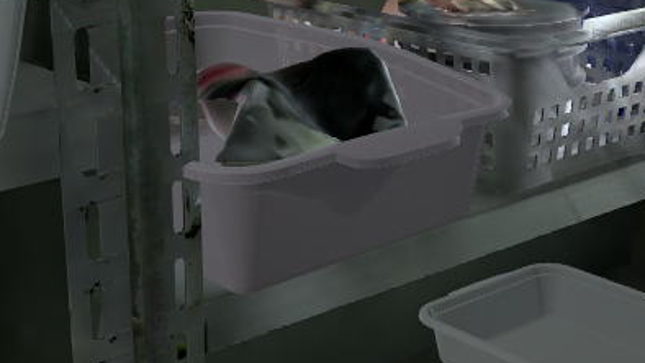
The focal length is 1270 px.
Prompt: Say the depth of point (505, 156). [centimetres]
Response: 82.8

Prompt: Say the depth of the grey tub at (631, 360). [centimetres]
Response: 132.4

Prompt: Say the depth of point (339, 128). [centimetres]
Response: 74.5

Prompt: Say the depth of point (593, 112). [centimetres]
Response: 86.4

